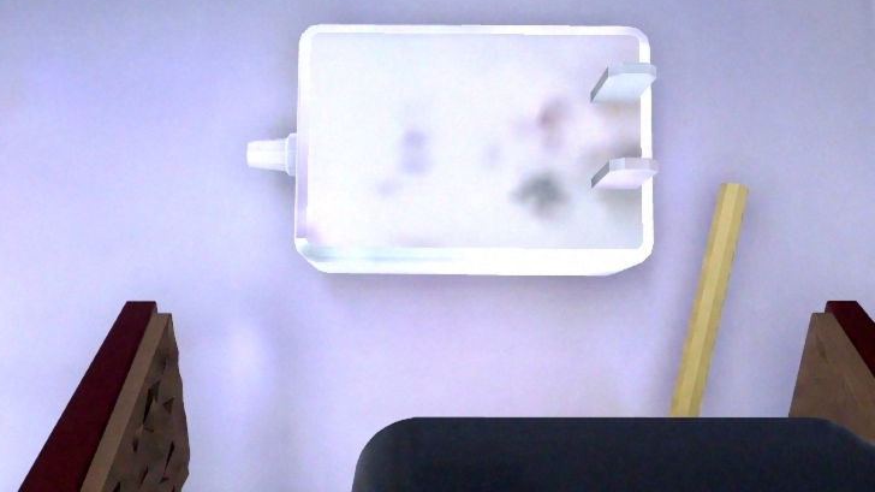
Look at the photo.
Q1. The surface at (194, 184) sideways from the fingers: how far? Measure in inches. No need to be exact. Leave out the unit. Positive means right.
A1. -2

Q2. Up or down in the image to point at the surface at (248, 71)?
A2. up

Q3. How far away is the surface at (89, 69) from the hand's fingertips? Measure in inches. No need to be exact. Leave out the unit.
A3. 4

Q4. What advance is still needed to bring the fingertips level with the surface at (194, 184)? Measure in inches. No need to be exact. Leave out the unit.
A4. 2

Q5. Need depth of the surface at (248, 71) from the camera. Measure in inches. No need to be exact. Leave out the unit.
A5. 7

Q6. Does reaching the surface at (248, 71) mean moving the hand left or right?
A6. left

